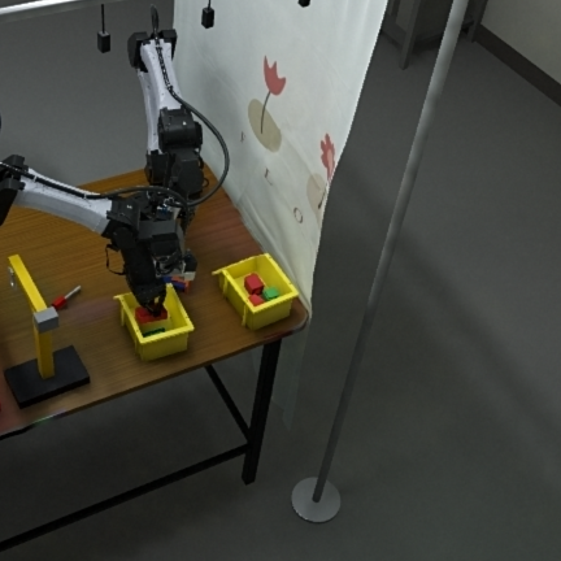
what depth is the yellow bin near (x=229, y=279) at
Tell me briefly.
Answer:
The yellow bin near (x=229, y=279) lies at roughly 7.1 feet from the camera.
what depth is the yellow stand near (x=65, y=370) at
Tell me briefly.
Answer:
The yellow stand near (x=65, y=370) lies at roughly 6.6 feet from the camera.
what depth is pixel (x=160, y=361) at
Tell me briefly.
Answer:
Pixel (x=160, y=361) lies at roughly 6.8 feet from the camera.
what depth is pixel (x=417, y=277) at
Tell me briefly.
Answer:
Pixel (x=417, y=277) lies at roughly 11.0 feet from the camera.
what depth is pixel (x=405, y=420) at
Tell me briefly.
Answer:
Pixel (x=405, y=420) lies at roughly 9.7 feet from the camera.
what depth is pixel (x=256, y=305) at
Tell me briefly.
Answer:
Pixel (x=256, y=305) lies at roughly 7.1 feet from the camera.
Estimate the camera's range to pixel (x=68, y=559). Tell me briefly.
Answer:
Pixel (x=68, y=559) has a depth from the camera of 8.4 feet.
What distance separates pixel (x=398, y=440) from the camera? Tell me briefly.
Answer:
The distance from the camera to pixel (x=398, y=440) is 9.5 feet.
